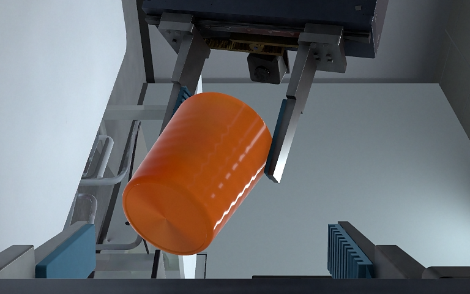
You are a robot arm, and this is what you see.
offset from gripper axis to the orange cup: Left 1.2 cm and up 0.8 cm
which closer to hand, the point at 246,119 or the point at 356,16: The point at 246,119
Wrist-cam up/down from the gripper axis toward the point at 194,44: Up
fingertip plane to the orange cup: 8.2 cm
the point at 194,44 lateral offset from the gripper axis: Left 2.0 cm
